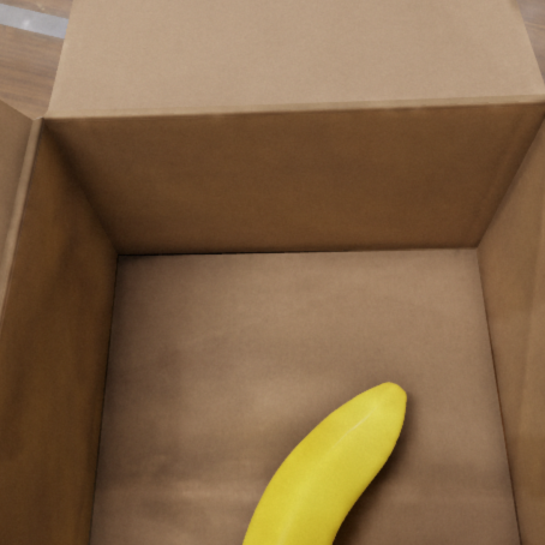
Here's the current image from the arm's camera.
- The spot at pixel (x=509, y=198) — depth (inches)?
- That's 12.5 in.
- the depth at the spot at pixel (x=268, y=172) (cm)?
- Approximately 30.6 cm.
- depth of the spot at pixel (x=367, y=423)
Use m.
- It's about 0.309 m away.
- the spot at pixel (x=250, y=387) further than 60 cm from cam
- No.
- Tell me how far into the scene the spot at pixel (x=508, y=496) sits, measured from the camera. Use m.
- Its depth is about 0.322 m.
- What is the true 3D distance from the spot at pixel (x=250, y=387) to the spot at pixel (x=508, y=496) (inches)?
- Looks like 5.4 in.
